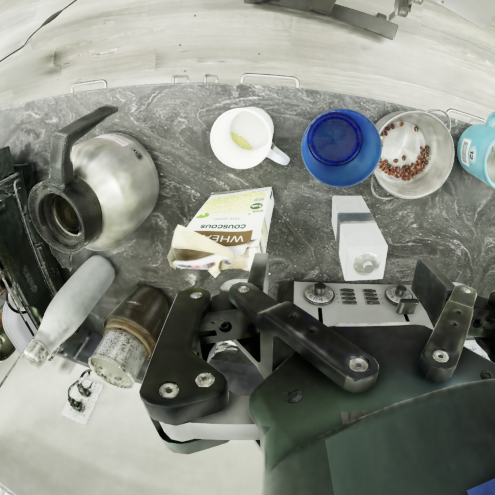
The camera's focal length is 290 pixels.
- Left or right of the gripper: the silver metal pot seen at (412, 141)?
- From what I can see, right.
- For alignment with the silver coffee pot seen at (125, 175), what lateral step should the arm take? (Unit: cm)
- Maybe 25 centimeters to the left.
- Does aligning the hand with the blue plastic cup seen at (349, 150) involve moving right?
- yes
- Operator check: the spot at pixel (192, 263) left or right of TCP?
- My answer: left.
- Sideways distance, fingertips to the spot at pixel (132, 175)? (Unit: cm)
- It comes to 24 centimeters to the left.
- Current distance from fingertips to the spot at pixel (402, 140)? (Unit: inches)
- About 12 inches.
